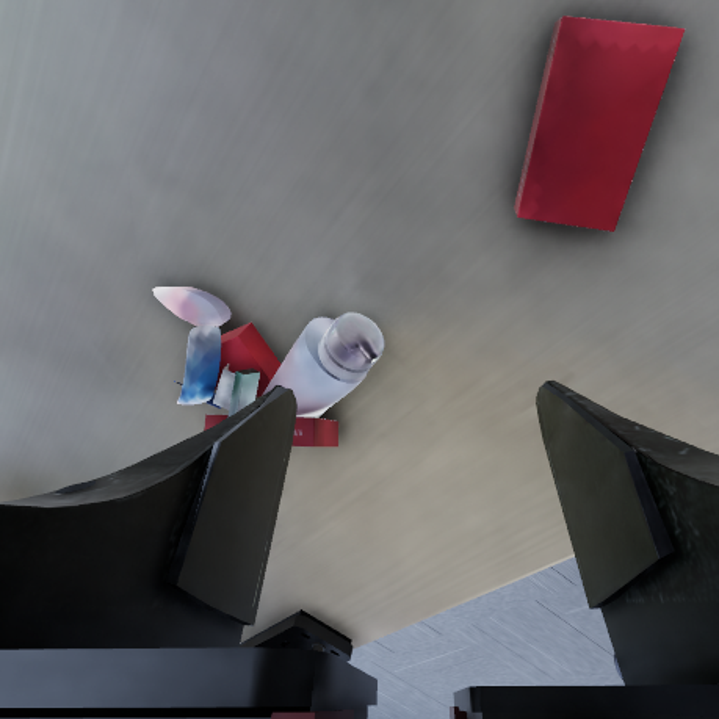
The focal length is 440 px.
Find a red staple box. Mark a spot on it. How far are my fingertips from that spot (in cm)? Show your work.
Where the fingertips would meet: pixel (412, 383), depth ≈ 14.5 cm
Red staple box: pixel (608, 104), depth ≈ 15.7 cm
Ahead = object depth - fingertip depth = 15.7 - 14.5 = 1.2 cm
Right of the fingertips ≈ 7.1 cm
Down from the fingertips ≈ -9.8 cm
Total distance = √(ahead² + right² + down²) = √(1.2² + 7.1² + (-9.8)²) = 12.2 cm
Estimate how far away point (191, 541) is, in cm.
8.4
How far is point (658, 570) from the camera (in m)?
0.084
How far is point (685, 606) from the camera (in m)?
0.076
